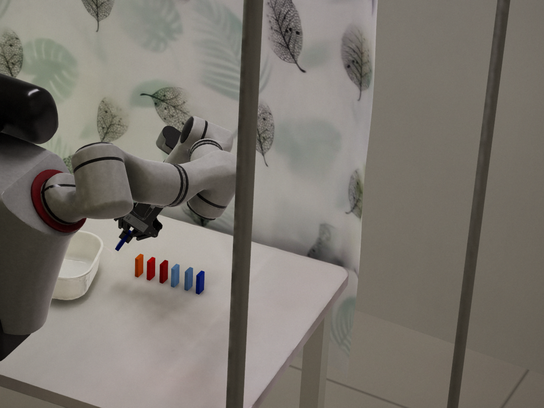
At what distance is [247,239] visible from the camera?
2461mm

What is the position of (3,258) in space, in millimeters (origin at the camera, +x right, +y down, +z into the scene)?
(-427, 86, 3016)

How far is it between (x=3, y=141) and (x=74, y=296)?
0.56 m

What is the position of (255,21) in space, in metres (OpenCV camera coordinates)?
(-0.020, -0.220, 2.288)

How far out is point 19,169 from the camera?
3.02 metres

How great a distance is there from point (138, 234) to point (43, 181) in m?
0.55

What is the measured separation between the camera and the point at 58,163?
3.07m

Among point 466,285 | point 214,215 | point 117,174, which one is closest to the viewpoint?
point 117,174

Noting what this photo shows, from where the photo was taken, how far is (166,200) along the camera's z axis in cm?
304.1

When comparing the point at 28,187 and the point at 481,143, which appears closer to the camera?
the point at 28,187

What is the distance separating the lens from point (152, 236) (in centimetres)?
352.7

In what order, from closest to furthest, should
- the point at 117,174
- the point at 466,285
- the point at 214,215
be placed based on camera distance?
1. the point at 117,174
2. the point at 214,215
3. the point at 466,285

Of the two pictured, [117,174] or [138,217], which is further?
[138,217]

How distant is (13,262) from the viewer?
3.02m

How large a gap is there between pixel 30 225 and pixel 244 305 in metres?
0.58

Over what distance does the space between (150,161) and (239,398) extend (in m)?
0.56

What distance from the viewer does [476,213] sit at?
3732mm

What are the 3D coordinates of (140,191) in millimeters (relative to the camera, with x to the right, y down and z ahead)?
(-209, -20, 3008)

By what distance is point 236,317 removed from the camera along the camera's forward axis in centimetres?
252.7

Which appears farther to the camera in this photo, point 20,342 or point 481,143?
point 481,143

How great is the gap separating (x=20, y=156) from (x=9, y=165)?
32 mm

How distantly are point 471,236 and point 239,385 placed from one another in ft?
4.16

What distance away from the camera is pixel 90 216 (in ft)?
9.64
